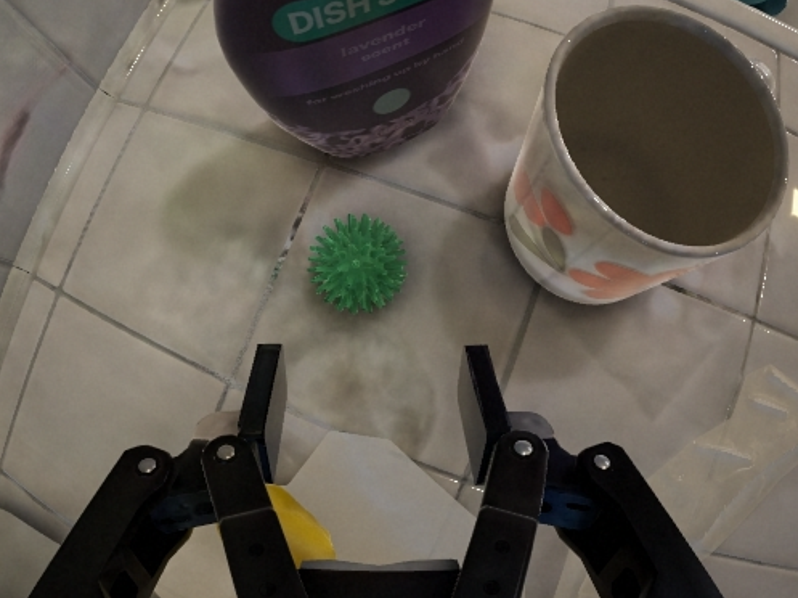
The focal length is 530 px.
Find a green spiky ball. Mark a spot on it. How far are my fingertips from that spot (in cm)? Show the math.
Where the fingertips would meet: at (371, 360), depth ≈ 16.1 cm
Green spiky ball: at (374, 251), depth ≈ 20.1 cm
Forward = object depth - fingertip depth = 20.1 - 16.1 = 4.0 cm
Right of the fingertips ≈ 0.2 cm
Down from the fingertips ≈ -3.3 cm
Distance = √(forward² + right² + down²) = √(4.0² + 0.2² + (-3.3)²) = 5.2 cm
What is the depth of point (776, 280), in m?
0.205
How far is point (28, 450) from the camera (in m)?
0.233
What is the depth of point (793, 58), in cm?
23.1
